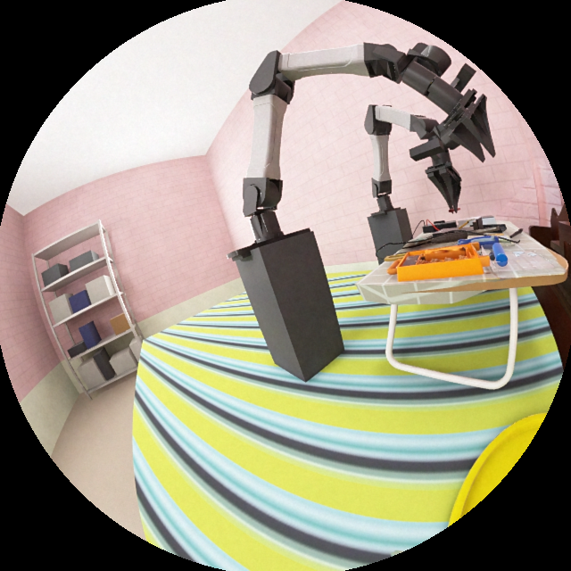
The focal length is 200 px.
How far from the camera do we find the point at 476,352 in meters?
0.267

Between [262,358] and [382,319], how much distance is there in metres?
0.388

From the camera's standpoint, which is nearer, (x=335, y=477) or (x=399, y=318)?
(x=335, y=477)

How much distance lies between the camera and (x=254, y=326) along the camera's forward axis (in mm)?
873

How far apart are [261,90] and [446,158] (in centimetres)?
45.9

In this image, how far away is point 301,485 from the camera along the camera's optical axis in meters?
0.183

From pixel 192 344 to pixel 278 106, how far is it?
0.966 metres

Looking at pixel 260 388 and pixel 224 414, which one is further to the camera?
pixel 260 388

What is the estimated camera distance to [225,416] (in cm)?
37.0

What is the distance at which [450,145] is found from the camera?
0.943 ft

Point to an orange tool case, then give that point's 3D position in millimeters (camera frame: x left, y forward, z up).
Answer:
(410, 274), at (-166, 230, 15)

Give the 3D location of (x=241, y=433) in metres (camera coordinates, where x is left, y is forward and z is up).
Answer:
(0.087, 0.314, -0.290)

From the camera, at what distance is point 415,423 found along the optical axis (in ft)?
0.710

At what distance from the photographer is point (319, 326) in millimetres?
437

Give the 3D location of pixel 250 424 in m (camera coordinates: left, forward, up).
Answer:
(0.071, 0.334, -0.280)

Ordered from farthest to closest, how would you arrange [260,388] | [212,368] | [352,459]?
[212,368] → [260,388] → [352,459]

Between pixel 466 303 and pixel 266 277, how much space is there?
0.592 metres

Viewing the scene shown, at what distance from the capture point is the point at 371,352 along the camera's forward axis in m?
0.441
